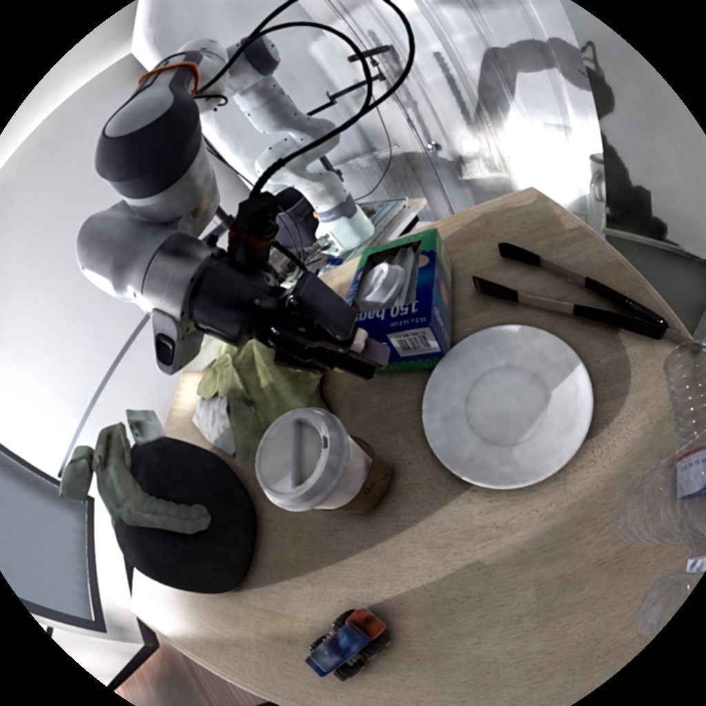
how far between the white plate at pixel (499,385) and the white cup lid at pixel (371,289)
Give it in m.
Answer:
0.202
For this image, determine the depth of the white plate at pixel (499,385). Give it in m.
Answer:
0.280
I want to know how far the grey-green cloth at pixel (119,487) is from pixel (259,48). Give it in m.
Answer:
0.686
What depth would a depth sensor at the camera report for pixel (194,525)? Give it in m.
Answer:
0.223
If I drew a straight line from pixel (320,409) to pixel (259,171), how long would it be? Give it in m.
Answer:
0.700
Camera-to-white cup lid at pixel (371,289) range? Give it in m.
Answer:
0.375
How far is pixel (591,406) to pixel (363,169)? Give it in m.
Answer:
1.575
